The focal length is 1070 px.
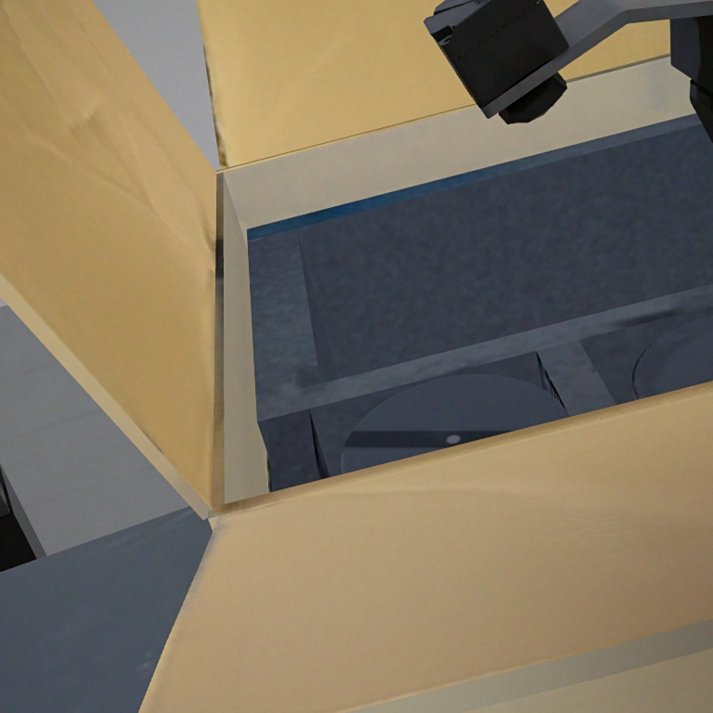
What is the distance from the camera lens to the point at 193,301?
0.801 ft

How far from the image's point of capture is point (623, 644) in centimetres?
9.4

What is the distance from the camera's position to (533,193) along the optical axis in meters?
0.339

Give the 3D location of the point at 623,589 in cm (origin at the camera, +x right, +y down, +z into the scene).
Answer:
(2.6, 2.3, 10.6)

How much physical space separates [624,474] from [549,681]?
58 millimetres

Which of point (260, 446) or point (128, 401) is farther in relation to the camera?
point (260, 446)

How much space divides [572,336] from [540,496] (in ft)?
0.349

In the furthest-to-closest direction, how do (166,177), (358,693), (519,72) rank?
(166,177) → (519,72) → (358,693)

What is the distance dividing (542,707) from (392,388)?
7.6 centimetres

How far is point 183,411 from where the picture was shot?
0.663ft

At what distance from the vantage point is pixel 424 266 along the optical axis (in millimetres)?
347

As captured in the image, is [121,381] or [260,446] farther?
[260,446]

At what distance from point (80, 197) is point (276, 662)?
129 mm

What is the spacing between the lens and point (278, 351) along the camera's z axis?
0.896 ft

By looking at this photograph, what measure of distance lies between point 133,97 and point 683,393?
17.6cm

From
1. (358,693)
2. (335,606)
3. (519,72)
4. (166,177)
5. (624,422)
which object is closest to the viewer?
(358,693)

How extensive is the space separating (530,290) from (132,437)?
0.203 metres

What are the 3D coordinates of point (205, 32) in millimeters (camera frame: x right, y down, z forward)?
(-52, -111, 367)

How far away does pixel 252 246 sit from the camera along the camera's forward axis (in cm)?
33.2

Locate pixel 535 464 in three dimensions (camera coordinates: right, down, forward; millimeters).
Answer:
(28, 17, 166)

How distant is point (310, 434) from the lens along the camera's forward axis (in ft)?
0.782

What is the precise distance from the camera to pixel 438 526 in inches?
5.71

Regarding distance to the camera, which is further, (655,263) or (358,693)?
(655,263)
